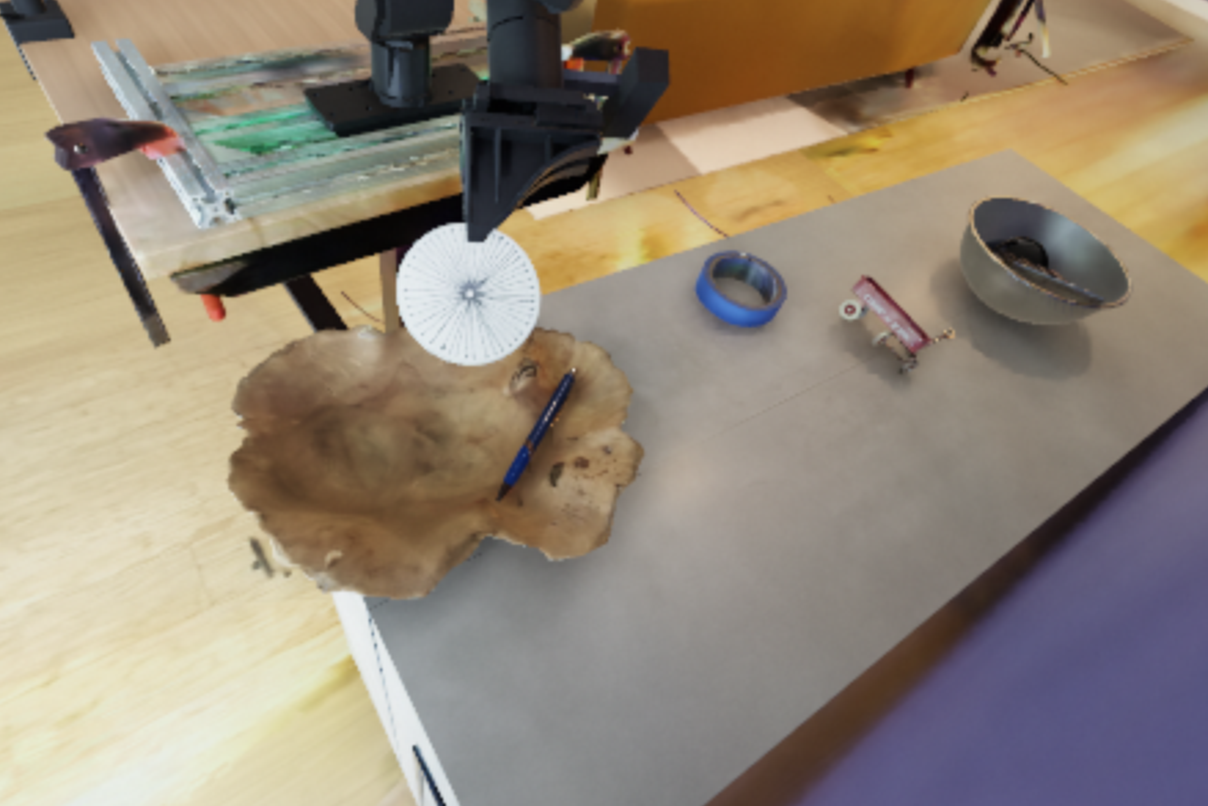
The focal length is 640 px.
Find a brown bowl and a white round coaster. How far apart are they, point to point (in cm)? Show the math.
Brown bowl: pixel (339, 496), depth ≈ 47.1 cm
White round coaster: pixel (482, 317), depth ≈ 47.0 cm
Offset across the image ≈ 16.8 cm
Depth offset = 47.1 - 47.0 = 0.1 cm
Total distance = √(offset across the image² + depth offset²) = √(16.8² + 0.1²) = 16.8 cm
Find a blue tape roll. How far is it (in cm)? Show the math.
Location: (774, 292)
Edge pixels: (702, 269), (778, 307)
Span in pixels = √((778 - 702)² + (307 - 269)²) = 85 px
True span ≈ 9.1 cm
Depth = focal length · true span / span in pixels = 640 · 9.1 / 85 = 68.5 cm
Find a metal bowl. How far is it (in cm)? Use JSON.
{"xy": [1080, 265], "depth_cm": 79.9}
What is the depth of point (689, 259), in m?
0.74
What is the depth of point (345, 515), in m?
0.45
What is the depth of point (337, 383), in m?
0.53
